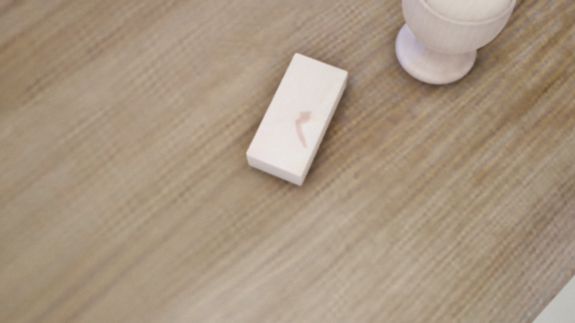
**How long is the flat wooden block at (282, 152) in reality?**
0.062 m

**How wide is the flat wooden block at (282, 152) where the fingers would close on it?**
0.030 m

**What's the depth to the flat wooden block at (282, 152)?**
0.260 m

